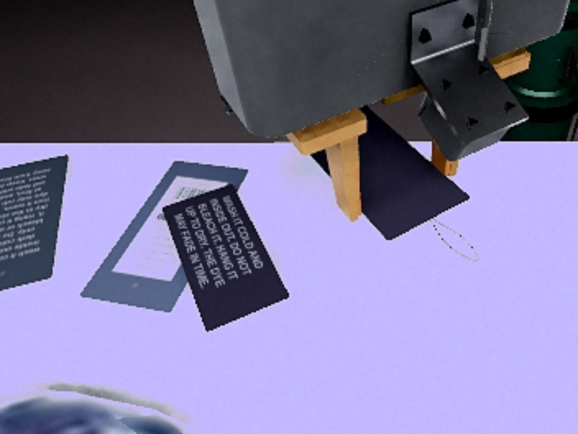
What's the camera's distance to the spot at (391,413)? 24.7 centimeters
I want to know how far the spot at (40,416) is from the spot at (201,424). 6.8 centimeters
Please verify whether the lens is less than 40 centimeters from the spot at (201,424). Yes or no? yes
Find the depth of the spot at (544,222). 30.9 centimeters
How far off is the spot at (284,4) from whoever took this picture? 14.5 centimeters
